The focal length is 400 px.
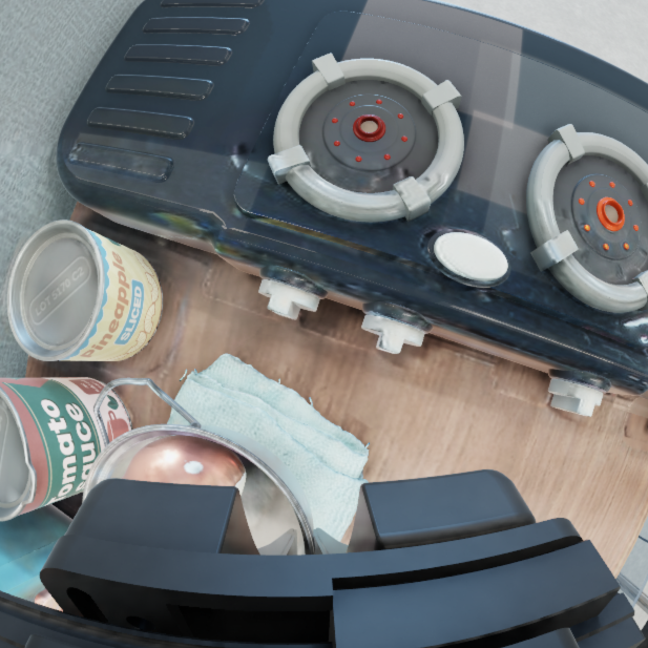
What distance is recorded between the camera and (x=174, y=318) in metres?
0.206

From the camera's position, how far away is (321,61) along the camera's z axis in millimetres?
149

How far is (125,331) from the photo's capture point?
0.178 metres

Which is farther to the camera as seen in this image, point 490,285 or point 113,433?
point 113,433

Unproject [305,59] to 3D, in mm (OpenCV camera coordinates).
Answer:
(-8, -124, 161)

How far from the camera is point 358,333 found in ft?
0.642

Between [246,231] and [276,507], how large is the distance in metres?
0.115

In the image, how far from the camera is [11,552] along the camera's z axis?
12.5cm

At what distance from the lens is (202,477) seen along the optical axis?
0.122 metres

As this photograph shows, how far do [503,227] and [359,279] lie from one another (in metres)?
0.062

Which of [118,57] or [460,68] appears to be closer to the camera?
[460,68]

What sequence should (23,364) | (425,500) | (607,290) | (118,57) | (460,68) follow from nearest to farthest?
(425,500) → (607,290) → (460,68) → (118,57) → (23,364)

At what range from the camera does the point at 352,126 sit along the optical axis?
15.1 cm

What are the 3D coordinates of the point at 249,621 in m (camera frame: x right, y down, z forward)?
(-0.008, 0.032, 0.035)

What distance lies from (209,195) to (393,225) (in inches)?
3.10

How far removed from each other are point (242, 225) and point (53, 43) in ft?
0.547

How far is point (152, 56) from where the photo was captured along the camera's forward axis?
0.173 meters
